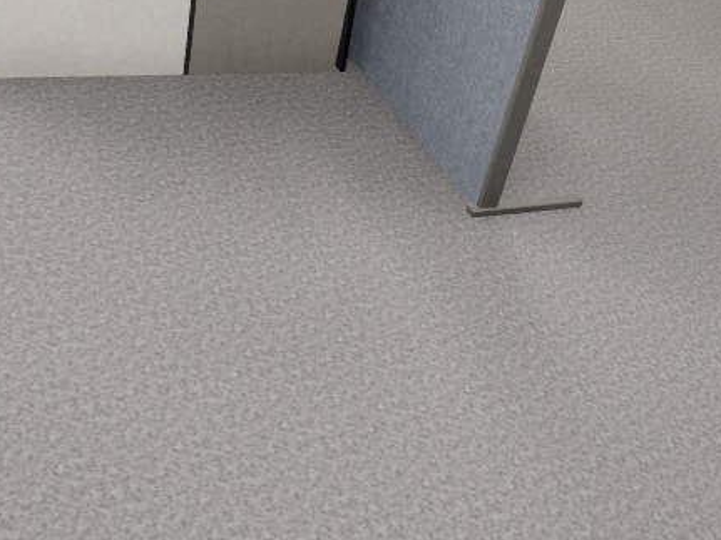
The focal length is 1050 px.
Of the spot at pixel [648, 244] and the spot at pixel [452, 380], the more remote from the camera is the spot at pixel [648, 244].
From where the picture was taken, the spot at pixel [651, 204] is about 7.5 ft away.
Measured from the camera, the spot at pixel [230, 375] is 5.3 ft away.
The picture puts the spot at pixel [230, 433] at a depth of 5.0 ft.
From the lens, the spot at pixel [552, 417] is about 5.5 ft away.
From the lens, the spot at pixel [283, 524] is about 4.6 ft away.
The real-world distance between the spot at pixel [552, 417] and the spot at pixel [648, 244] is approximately 2.1 ft.
